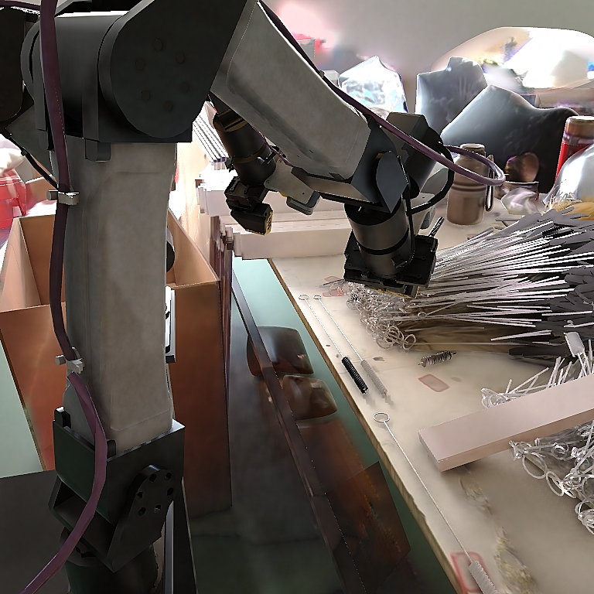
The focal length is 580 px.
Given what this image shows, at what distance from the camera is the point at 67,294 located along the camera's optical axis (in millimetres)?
363

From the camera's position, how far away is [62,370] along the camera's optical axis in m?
1.157

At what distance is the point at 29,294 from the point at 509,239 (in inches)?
46.32

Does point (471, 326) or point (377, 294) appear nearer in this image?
point (471, 326)

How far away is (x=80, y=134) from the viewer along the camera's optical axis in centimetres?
33.2

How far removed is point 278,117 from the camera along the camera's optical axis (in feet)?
1.350

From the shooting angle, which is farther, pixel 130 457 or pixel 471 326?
pixel 471 326

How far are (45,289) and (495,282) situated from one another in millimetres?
1322

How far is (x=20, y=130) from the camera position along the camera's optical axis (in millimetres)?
686

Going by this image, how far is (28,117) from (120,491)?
497 millimetres

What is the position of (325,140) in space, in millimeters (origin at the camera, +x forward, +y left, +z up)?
(450, -22, 122)

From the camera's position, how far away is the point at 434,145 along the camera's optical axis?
1.923ft

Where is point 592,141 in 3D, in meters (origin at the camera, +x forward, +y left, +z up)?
(1.188, -0.604, 0.318)

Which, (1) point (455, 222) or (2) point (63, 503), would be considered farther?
(1) point (455, 222)

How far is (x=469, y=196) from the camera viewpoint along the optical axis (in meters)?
1.218

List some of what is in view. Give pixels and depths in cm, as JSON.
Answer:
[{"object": "white brush", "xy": [476, 569], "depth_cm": 46.5}, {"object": "long cardboard box", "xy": [483, 437], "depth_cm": 58.0}]

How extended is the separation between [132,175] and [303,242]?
774mm

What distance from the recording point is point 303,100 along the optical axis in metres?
0.420
